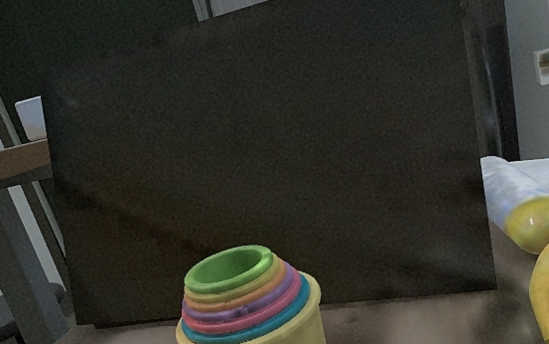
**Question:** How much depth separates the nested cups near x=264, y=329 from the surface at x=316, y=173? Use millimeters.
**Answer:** 77

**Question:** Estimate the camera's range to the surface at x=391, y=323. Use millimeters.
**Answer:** 275

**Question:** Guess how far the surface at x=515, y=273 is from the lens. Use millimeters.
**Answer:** 290

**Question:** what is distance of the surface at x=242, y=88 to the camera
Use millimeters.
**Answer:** 304

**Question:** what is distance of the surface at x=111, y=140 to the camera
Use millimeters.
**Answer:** 348

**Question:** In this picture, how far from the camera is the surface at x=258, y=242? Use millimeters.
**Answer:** 320

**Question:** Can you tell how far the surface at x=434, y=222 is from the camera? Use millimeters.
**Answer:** 280

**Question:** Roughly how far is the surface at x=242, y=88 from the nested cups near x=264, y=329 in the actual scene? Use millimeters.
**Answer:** 162

